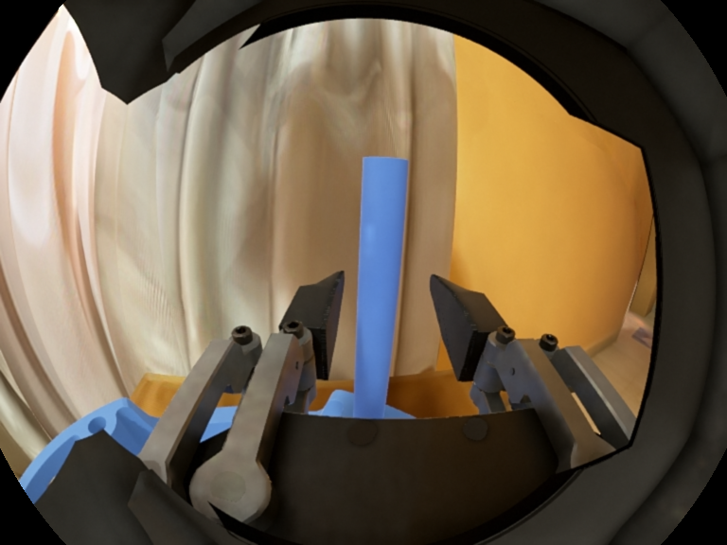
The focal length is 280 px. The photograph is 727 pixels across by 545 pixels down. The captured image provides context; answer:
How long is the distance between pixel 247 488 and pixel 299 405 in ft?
0.139

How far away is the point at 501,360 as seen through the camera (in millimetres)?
62

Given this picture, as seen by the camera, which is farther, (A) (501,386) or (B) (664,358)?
(A) (501,386)

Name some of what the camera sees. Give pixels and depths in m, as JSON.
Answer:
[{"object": "blue tube", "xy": [378, 251], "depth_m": 0.125}]

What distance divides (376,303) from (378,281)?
11mm

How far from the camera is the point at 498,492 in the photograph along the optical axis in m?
0.029

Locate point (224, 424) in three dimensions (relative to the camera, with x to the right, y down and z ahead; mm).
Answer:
(-120, 132, 195)

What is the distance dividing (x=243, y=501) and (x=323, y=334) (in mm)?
53

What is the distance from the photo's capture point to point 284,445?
0.123 feet

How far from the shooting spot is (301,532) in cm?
2.4

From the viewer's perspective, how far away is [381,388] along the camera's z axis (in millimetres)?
155

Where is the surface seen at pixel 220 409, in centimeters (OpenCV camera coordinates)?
(-13.0, 12.4, 20.8)

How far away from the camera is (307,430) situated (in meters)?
0.041

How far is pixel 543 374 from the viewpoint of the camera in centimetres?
4.4

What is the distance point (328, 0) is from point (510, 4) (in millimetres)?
12

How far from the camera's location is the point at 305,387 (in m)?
0.070

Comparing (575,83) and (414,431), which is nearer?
(575,83)

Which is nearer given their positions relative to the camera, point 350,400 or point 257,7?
point 257,7
